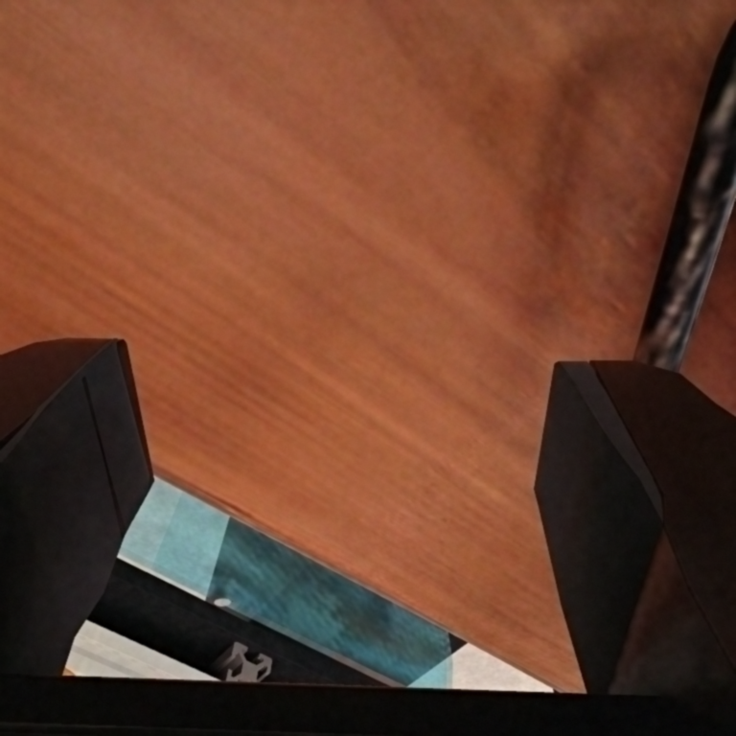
Does the gap between the lens and the surface at x=131, y=28 exceed 5 centimetres? Reply YES or NO.
YES
7 centimetres: is the surface at x=729, y=180 farther than that from the camera? Reply YES or NO.
YES
What's the camera's distance to the surface at x=732, y=147 in centimeters? Roughly is fine.
9
Could you estimate how far the surface at x=180, y=78 is from the camera in centimeters? Roughly is fine.
12
What's the as-the-crow-flies distance from the surface at x=548, y=52 to the surface at x=488, y=129 in centimeters? Roughly is fine.
2
What is the distance between the camera and the surface at x=548, y=52 in centimeters? Roughly is fine.
12
